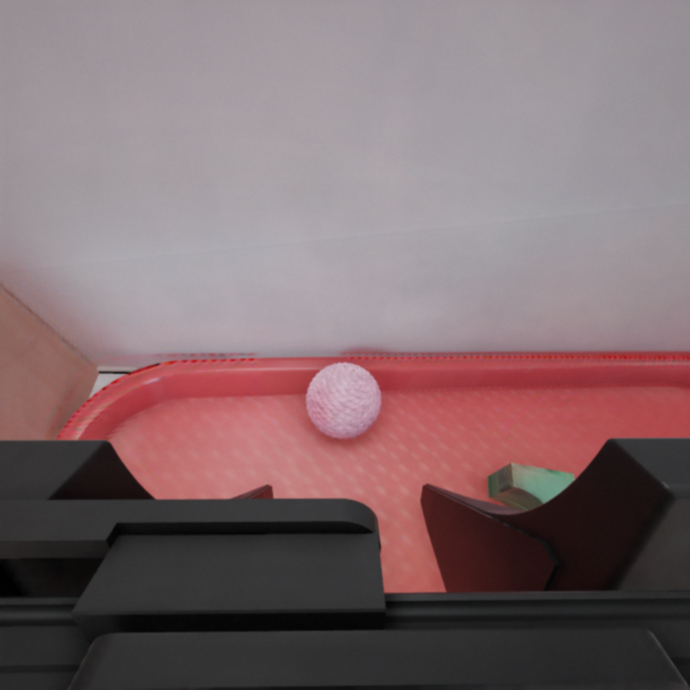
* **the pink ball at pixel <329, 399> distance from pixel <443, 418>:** 3.0 in.
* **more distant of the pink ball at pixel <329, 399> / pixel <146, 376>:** Pixel <146, 376>.
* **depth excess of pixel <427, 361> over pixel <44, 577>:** 6.3 in.
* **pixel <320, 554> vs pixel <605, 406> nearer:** Pixel <320, 554>.
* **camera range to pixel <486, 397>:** 8.1 in.
